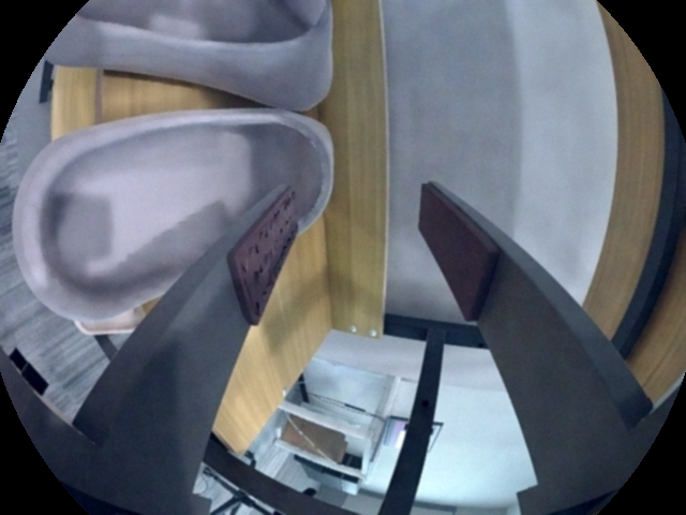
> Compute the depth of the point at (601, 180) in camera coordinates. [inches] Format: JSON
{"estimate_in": 7.3}
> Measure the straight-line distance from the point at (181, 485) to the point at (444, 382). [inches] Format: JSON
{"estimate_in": 18.9}
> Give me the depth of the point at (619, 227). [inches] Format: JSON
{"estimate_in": 5.8}
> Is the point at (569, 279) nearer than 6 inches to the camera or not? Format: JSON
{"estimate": false}
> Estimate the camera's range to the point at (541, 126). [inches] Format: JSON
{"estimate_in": 8.0}
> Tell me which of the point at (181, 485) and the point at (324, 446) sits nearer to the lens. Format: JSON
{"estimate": "point at (181, 485)"}
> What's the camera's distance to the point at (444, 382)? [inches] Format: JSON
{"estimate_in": 15.8}
